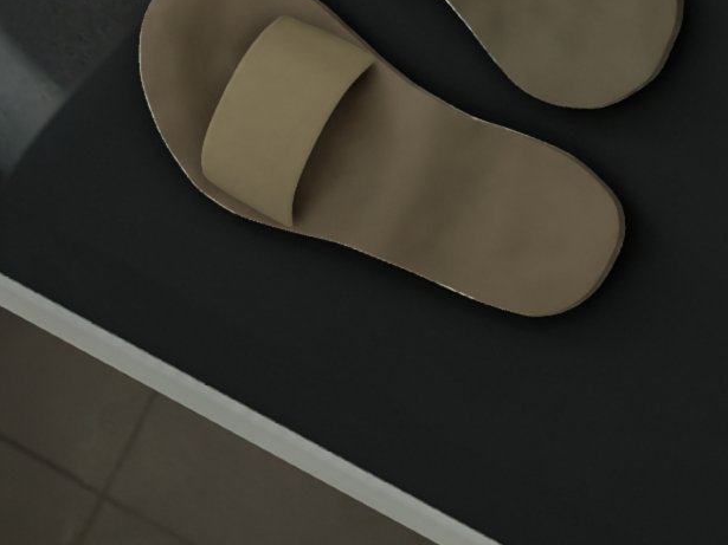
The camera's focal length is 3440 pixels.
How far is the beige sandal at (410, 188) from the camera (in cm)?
167.1
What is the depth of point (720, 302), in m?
1.627
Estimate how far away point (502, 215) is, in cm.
163.8
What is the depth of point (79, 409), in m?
2.627
